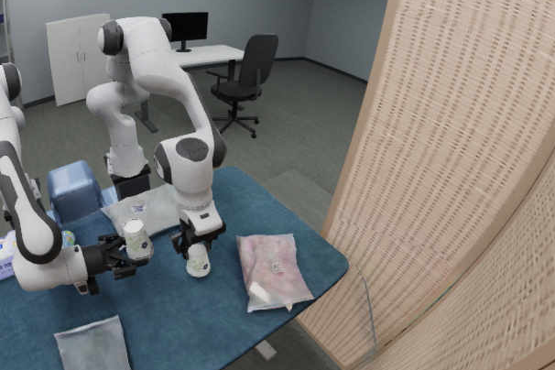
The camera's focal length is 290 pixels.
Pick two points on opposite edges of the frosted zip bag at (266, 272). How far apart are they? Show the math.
Real span ≈ 16.7 cm
Opposite edges: (243, 276), (298, 268)
Span in pixels = √((298 − 243)² + (276 − 268)²) = 56 px
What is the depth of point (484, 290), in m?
0.41
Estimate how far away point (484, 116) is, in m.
0.51
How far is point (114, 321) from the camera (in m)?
0.62
